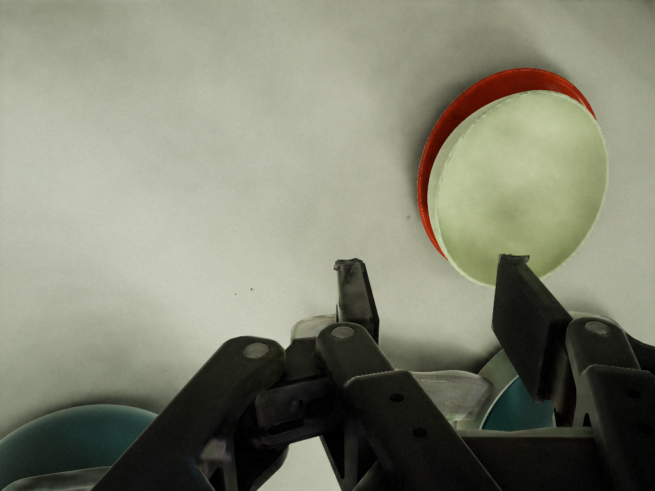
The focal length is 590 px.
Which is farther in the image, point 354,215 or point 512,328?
point 354,215

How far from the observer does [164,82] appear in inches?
8.81

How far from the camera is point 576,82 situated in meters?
0.281

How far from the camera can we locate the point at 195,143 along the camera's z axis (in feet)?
0.770

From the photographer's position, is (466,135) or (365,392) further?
(466,135)

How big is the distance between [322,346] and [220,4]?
154 millimetres

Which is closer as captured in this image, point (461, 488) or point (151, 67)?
point (461, 488)

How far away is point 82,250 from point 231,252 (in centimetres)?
5.9

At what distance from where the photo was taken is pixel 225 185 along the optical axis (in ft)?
0.801

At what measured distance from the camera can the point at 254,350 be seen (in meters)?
0.119

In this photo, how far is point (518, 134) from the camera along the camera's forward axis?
10.37 inches

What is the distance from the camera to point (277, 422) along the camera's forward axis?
12.0 centimetres

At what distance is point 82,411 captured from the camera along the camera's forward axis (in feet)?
0.789

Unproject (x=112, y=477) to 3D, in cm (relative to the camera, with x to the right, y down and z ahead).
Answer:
(-3.2, 3.4, 8.7)

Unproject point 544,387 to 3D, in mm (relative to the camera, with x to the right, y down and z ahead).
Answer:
(51, 34, 141)

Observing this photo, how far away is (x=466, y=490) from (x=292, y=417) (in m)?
0.049

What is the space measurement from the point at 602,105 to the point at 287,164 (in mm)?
161
